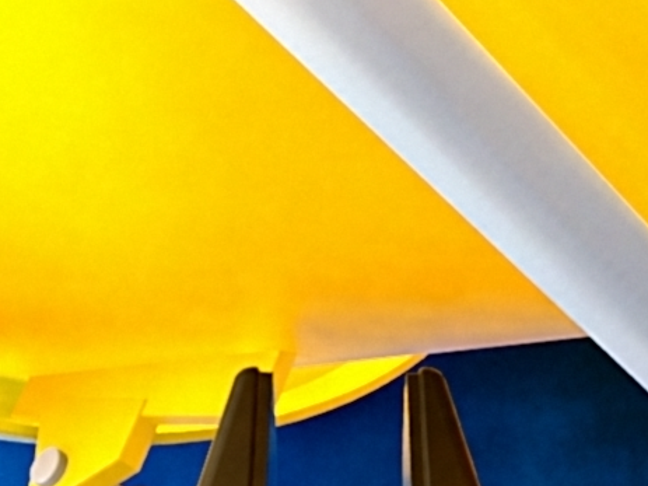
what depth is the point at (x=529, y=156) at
0.064 m

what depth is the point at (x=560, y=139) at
0.065 m

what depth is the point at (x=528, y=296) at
0.115 m

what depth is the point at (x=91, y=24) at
0.092 m

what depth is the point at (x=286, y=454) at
0.219 m

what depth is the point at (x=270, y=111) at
0.094 m

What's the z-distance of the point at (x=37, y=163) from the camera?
0.109 m

